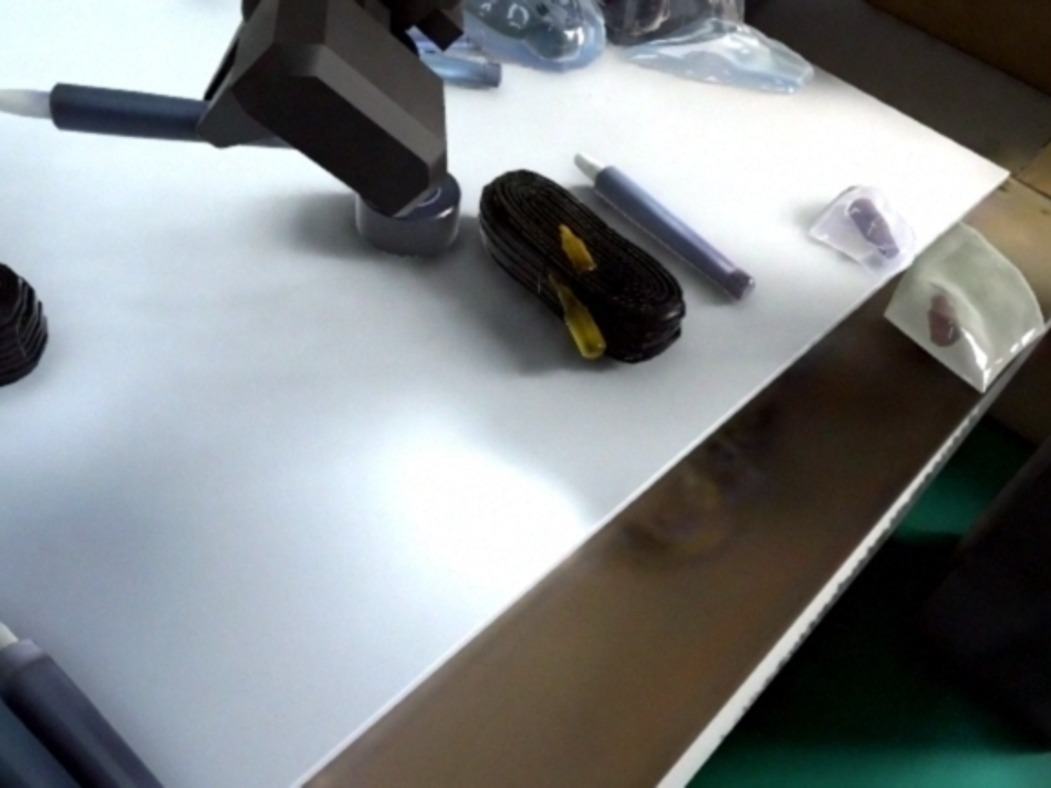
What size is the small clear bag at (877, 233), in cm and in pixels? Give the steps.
True size: about 5.4 cm
Edge pixels: (830, 202), (913, 258)
Size in pixels = sqrt((913 - 830)^2 + (258 - 202)^2) = 100 px
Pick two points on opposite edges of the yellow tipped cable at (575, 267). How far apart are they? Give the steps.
True size: about 4.8 cm
Edge pixels: (541, 300), (616, 230)
Size in pixels = sqrt((616 - 541)^2 + (300 - 230)^2) = 103 px
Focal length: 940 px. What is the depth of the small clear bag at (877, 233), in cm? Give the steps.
Distance from the camera = focal length * true size / size in pixels = 940 * 5.4 / 100 = 50.8 cm
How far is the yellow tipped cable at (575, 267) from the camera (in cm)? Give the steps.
Distance from the camera = focal length * true size / size in pixels = 940 * 4.8 / 103 = 43.8 cm
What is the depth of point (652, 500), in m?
0.384
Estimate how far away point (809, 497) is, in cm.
40.1
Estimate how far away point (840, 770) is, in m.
0.677
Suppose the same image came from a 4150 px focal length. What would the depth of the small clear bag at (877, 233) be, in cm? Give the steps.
Distance from the camera = focal length * true size / size in pixels = 4150 * 5.4 / 100 = 224.1 cm
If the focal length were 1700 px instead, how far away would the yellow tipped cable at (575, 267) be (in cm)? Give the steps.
Distance from the camera = focal length * true size / size in pixels = 1700 * 4.8 / 103 = 79.2 cm
